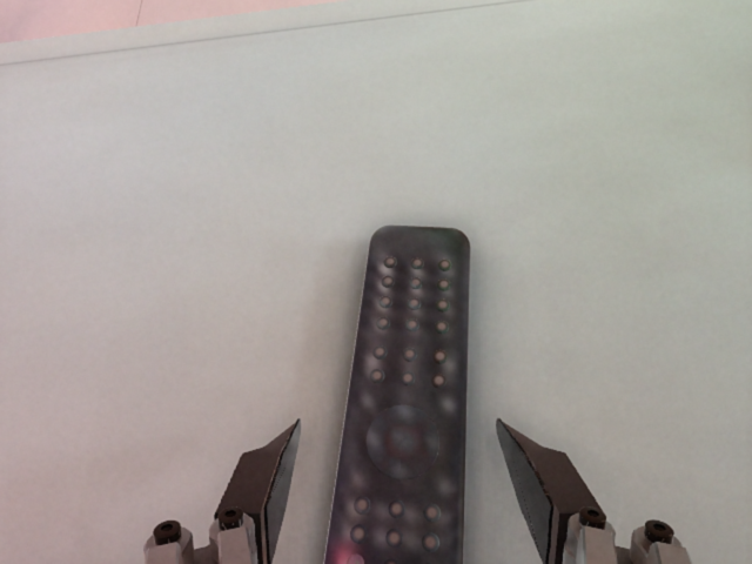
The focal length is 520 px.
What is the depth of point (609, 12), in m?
0.34
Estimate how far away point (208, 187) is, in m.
0.28
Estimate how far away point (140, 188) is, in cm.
28.8
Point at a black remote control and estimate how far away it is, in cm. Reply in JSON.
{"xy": [397, 430], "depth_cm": 19.0}
